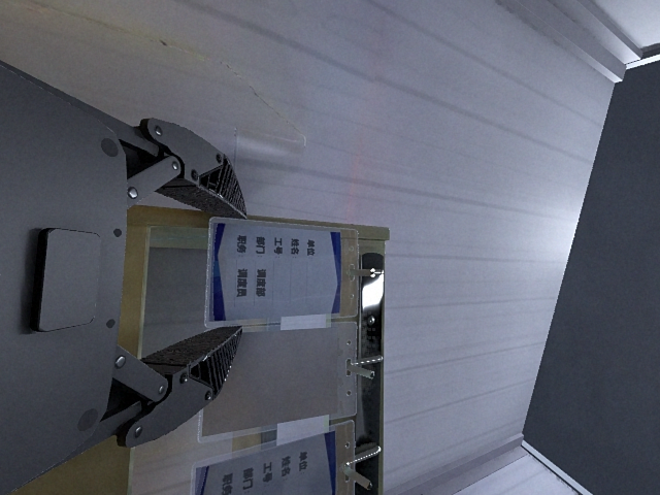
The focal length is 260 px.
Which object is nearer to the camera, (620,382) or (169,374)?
(169,374)

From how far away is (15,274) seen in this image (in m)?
0.049

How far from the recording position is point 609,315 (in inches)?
52.76

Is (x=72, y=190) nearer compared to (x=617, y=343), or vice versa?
(x=72, y=190)

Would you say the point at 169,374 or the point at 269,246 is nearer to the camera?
the point at 169,374

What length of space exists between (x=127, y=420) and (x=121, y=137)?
99mm

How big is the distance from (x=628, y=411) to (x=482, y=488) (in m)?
1.127

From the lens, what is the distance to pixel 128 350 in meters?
0.163

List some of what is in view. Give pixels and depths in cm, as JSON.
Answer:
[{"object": "id card", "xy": [293, 373], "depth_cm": 20.1}]

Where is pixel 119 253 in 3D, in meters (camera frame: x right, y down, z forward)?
(-0.057, 0.002, 0.070)

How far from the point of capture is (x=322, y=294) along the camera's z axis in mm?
208

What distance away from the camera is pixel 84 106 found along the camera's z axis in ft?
0.256

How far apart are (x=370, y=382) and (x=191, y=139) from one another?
0.756 ft

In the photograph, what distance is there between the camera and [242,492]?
17.2cm

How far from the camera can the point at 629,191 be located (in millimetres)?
1301

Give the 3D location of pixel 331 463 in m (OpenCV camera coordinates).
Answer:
(0.000, 0.166, 0.201)

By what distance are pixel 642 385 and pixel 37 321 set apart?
79.19 inches

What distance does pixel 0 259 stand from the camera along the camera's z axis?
47 mm
